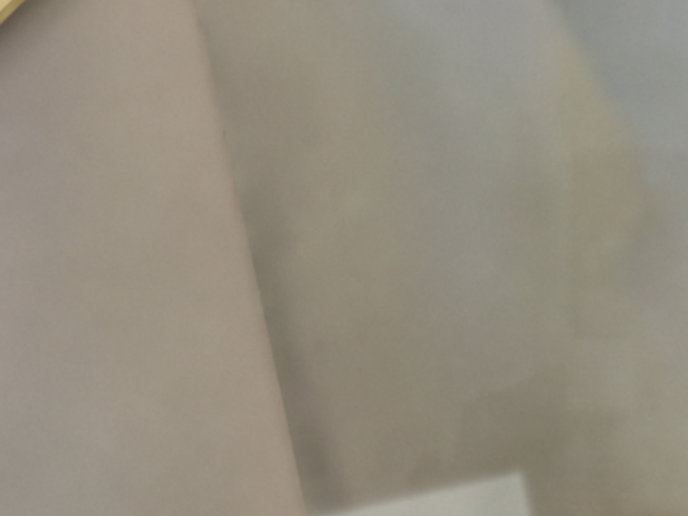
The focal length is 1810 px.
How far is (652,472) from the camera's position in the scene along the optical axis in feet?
0.623

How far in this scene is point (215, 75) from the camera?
7.79 inches

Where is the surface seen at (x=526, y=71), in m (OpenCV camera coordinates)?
(0.019, -0.020, 0.192)

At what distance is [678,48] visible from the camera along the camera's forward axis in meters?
0.189

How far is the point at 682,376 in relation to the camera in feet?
0.621

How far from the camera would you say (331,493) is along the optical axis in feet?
0.643

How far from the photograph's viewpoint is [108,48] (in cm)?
20.4

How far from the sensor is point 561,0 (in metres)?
0.191

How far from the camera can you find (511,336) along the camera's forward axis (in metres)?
0.192

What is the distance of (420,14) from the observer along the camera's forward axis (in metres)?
0.194
